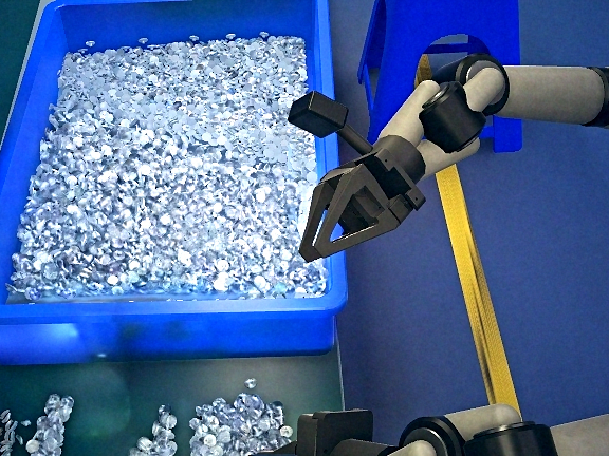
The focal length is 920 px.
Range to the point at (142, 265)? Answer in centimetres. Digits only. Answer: 108.7
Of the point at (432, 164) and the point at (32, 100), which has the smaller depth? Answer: point at (432, 164)
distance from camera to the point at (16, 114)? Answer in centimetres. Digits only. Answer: 117.6
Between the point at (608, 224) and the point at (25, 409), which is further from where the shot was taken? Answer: point at (608, 224)
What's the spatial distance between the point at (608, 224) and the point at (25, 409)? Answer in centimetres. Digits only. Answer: 160.0
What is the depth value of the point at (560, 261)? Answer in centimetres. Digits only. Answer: 212.5
